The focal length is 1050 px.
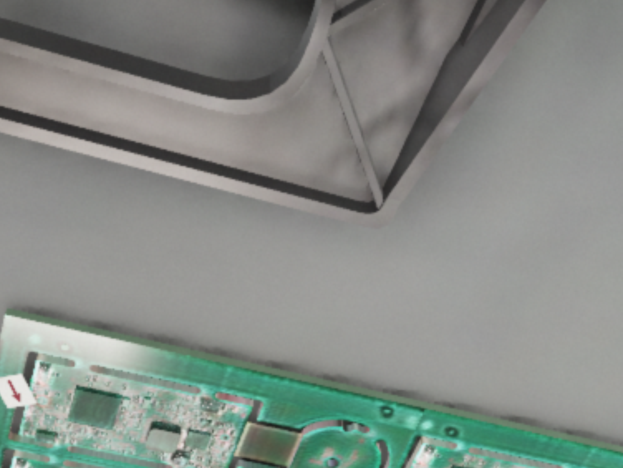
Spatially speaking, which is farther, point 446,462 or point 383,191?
point 446,462

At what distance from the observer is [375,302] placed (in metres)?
0.158

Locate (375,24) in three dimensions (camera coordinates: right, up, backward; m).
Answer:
(0.006, 0.021, -0.106)

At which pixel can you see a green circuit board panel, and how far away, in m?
(111,448), 0.170 m

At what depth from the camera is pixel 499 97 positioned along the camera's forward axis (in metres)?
0.140

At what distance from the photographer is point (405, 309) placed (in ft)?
0.522

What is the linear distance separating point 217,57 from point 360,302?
45 millimetres

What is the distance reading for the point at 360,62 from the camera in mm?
108

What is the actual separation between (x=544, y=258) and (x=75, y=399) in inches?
2.95

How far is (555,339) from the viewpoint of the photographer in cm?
16.3

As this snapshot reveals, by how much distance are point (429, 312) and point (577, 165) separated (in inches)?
1.26

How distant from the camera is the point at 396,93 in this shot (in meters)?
0.110

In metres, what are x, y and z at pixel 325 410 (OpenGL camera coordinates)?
(0.002, -0.028, -0.167)

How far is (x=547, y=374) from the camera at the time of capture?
6.59 inches

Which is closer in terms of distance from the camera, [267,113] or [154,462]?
[267,113]

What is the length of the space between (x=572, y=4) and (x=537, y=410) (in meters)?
0.070

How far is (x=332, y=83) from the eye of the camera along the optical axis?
0.110 metres

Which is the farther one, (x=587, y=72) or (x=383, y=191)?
(x=587, y=72)
